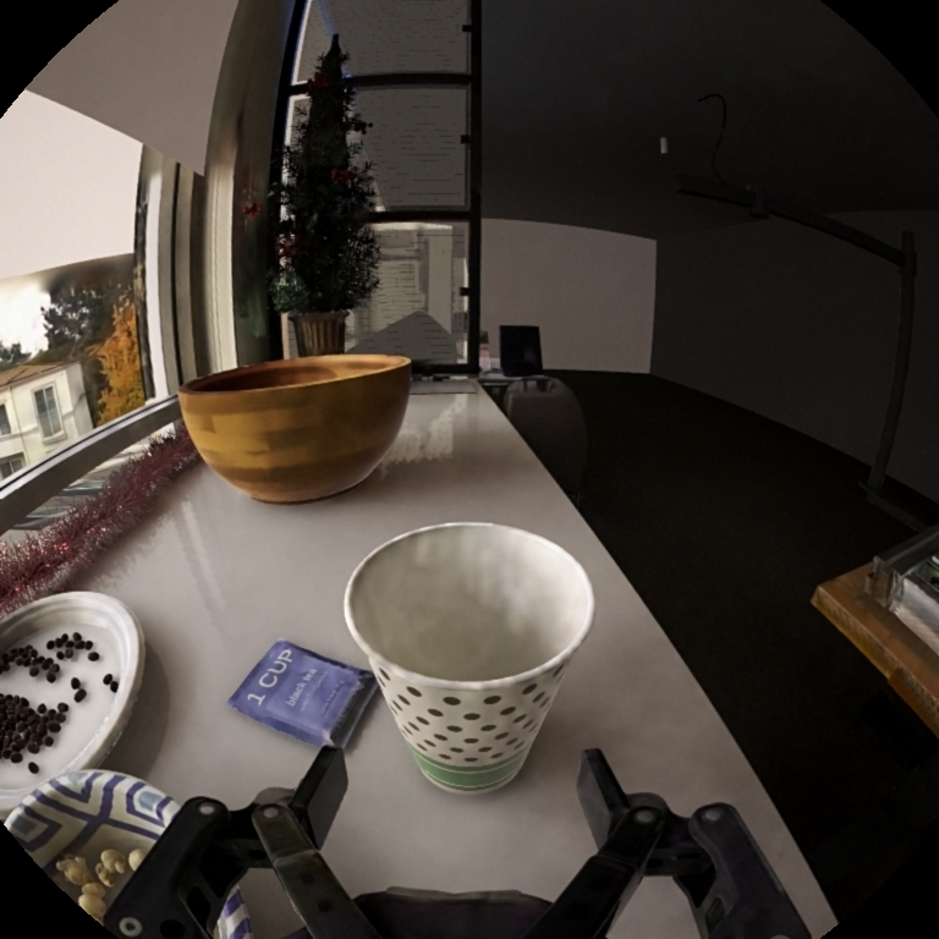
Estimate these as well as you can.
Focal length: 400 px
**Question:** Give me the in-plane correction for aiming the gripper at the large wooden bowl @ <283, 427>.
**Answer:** About 17.0 cm left and 15.8 cm up.

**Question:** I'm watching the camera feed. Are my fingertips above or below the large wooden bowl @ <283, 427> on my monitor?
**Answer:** In the photo, the fingertips are below the large wooden bowl @ <283, 427>.

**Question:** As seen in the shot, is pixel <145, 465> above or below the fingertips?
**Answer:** Pixel <145, 465> appears above the fingertips in the shot.

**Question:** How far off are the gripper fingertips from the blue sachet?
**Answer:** approx 13.3 cm

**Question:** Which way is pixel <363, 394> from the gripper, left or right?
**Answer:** Pixel <363, 394>? left.

